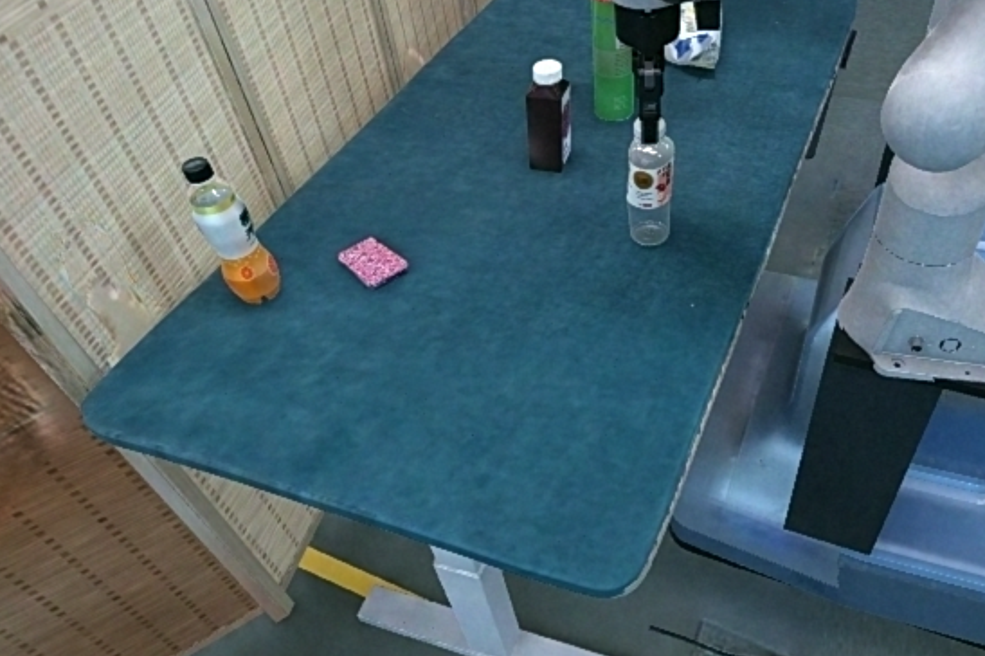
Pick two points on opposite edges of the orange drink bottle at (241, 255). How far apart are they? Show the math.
Real span ≈ 17.0 cm
Endpoints: (202, 183), (263, 295)
Apparent span = √((263 − 202)² + (295 − 183)²) = 128 px
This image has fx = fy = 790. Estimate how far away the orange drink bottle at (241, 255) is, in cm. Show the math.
Depth = focal length × real span ÷ apparent span = 790 × 17.0 ÷ 128 = 104.9 cm
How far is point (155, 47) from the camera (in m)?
1.044
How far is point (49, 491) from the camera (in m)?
1.079
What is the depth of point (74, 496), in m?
1.107
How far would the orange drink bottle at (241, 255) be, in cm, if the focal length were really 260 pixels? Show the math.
Depth = focal length × real span ÷ apparent span = 260 × 17.0 ÷ 128 = 34.5 cm
